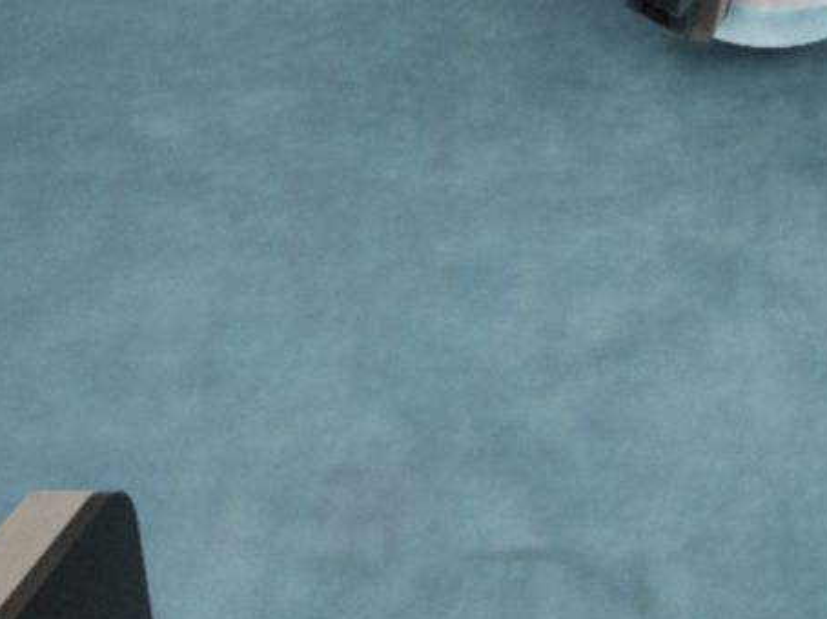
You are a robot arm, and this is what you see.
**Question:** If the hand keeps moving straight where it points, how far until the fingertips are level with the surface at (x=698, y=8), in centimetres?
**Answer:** 15.3 cm

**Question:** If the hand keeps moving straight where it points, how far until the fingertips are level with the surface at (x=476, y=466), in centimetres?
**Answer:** 12.2 cm

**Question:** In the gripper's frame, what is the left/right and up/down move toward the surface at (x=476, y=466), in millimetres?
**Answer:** Left 24 mm, down 55 mm

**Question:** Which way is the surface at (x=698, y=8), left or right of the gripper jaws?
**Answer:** Right

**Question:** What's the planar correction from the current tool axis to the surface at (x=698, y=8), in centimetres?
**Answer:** Right 2.2 cm, up 3.6 cm

